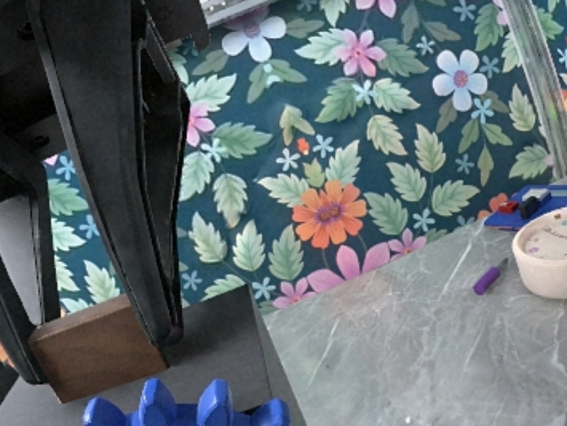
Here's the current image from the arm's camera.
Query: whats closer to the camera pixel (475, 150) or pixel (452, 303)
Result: Pixel (452, 303).
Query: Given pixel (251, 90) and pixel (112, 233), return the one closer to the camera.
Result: Pixel (112, 233).
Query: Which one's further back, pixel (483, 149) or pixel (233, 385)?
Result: Pixel (483, 149).
